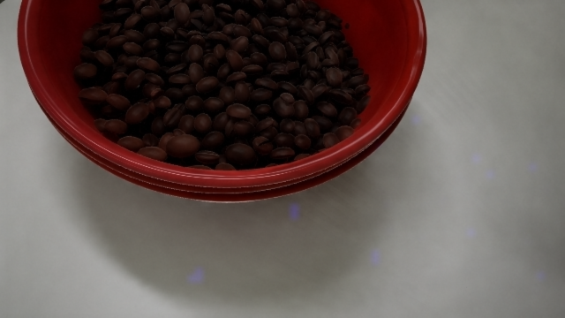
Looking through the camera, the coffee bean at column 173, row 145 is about 241 mm away.
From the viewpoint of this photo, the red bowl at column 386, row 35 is 271 mm away.
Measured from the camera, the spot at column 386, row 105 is 227 mm away.
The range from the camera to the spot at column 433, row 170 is 295 mm.
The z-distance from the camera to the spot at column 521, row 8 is 363 mm.
